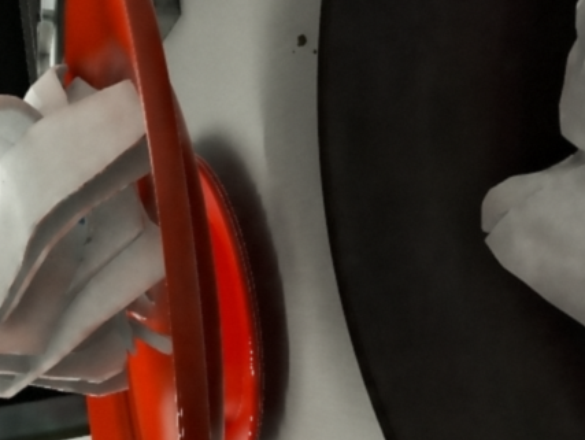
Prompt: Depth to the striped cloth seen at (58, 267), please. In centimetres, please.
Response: It's about 20.0 centimetres away.

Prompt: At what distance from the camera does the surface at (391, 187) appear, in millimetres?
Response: 252 millimetres, roughly.

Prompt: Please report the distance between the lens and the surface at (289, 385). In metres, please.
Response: 0.443 metres.

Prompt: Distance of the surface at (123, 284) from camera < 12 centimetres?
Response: Nope.

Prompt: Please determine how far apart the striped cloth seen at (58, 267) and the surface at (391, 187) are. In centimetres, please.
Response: Around 12.0 centimetres.

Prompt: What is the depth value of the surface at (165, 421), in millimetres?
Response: Roughly 232 millimetres.

